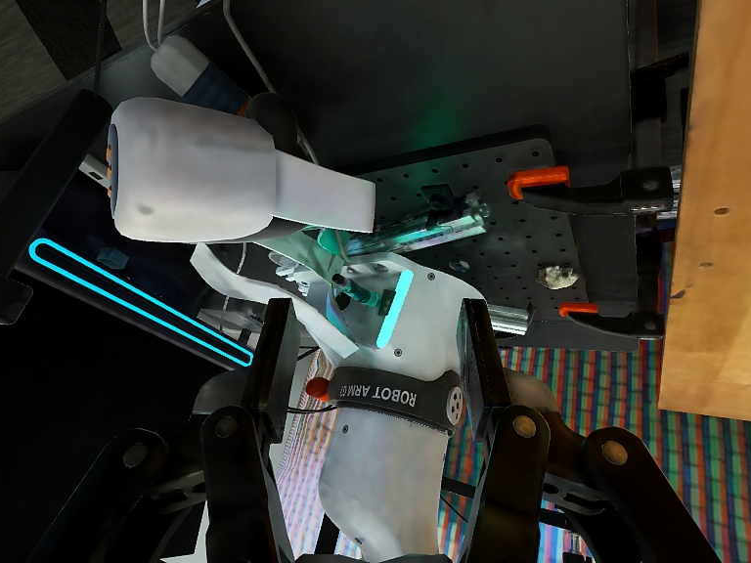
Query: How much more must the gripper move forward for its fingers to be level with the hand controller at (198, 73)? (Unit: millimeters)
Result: 208
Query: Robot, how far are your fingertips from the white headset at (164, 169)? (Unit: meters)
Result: 0.160
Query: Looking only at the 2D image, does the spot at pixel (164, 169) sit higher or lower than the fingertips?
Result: Higher
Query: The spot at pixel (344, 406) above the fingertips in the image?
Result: No
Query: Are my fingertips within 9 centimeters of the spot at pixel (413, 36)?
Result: No
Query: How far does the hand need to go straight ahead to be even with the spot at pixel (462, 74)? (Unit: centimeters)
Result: 18.8
